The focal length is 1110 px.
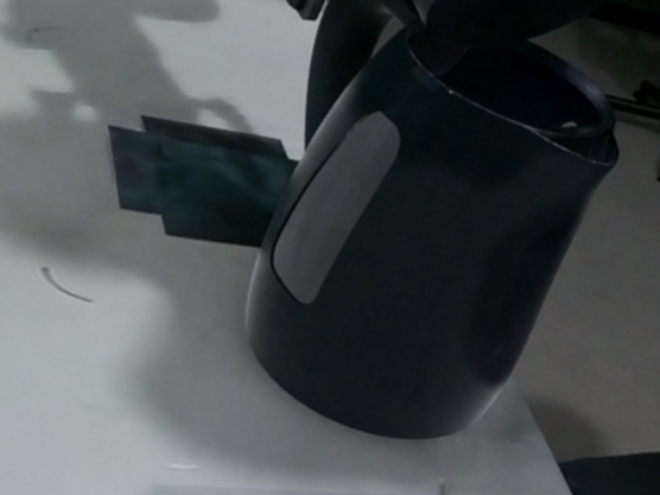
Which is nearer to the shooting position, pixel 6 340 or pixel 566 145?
pixel 566 145

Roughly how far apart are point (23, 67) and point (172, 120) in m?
0.11

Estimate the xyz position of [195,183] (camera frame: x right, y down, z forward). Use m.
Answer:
(-0.089, -0.043, 0.748)

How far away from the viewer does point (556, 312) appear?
2268 millimetres

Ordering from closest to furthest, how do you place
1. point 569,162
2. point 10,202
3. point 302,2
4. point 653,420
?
point 569,162 → point 302,2 → point 10,202 → point 653,420

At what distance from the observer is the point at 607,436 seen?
1.96 metres

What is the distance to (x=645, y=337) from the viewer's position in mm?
2295

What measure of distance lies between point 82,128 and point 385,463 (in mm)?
333

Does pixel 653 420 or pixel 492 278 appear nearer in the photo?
pixel 492 278

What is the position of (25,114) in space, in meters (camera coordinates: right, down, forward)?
(-0.201, -0.088, 0.756)

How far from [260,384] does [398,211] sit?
134 mm

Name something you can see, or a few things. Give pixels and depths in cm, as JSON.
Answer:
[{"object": "kettle", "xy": [363, 283], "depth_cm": 54.5}]

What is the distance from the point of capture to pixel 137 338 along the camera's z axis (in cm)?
59.8

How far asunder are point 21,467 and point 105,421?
0.05 m

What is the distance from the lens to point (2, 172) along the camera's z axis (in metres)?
0.69

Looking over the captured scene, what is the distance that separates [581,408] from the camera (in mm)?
2008

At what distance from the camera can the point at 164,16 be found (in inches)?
37.96

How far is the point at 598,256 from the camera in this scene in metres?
2.54
